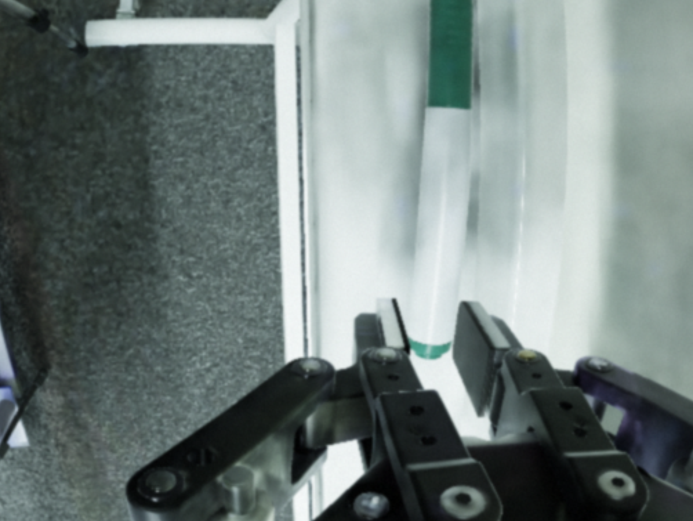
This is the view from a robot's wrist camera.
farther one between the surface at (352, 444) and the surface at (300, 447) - The surface at (352, 444)
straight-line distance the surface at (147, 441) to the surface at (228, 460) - 94 cm
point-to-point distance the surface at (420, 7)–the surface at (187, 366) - 82 cm
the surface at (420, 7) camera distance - 17 cm
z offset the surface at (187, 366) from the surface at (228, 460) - 79 cm
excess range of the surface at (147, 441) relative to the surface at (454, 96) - 72 cm
